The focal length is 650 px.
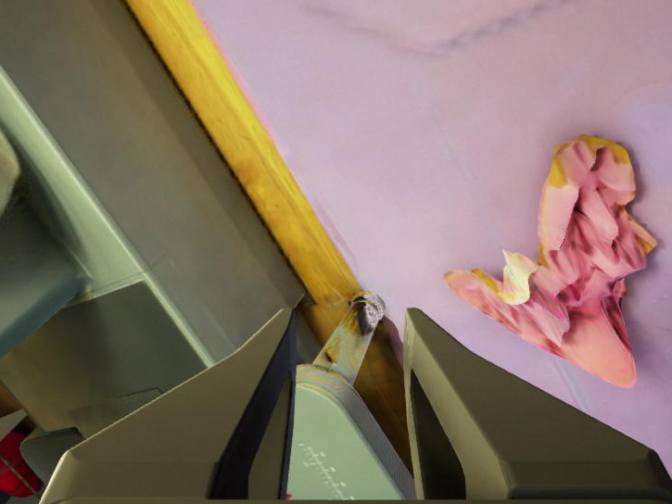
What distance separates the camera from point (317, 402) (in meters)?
0.297

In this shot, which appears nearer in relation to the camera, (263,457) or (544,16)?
(263,457)

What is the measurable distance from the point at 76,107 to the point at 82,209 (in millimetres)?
44

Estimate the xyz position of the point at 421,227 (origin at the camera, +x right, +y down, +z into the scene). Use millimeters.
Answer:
(43, -12, 331)

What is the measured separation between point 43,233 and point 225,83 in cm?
11.4

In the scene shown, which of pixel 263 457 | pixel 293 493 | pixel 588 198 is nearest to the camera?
pixel 263 457

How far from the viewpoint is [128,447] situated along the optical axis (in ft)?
0.250

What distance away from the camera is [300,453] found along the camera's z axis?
32.1cm

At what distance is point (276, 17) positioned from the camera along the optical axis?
300 millimetres

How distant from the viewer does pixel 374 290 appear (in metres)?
0.362

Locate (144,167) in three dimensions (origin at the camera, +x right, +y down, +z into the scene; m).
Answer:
(-0.090, -0.040, 0.306)

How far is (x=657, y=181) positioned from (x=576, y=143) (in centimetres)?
4.2

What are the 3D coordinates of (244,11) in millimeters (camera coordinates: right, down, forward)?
(-43, -112, 304)

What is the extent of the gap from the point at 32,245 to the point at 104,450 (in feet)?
0.789

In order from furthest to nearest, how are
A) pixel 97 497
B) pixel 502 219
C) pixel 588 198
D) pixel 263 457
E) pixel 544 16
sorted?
1. pixel 502 219
2. pixel 588 198
3. pixel 544 16
4. pixel 263 457
5. pixel 97 497

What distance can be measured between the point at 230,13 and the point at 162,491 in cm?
27.6

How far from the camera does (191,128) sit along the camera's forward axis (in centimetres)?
33.9

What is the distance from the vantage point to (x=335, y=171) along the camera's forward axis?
33.2 cm

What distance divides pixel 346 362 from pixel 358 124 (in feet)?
0.378

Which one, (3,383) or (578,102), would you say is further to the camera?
(3,383)

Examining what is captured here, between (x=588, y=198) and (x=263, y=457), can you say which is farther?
(x=588, y=198)

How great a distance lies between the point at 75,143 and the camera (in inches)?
10.98

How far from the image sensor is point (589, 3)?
0.254 m
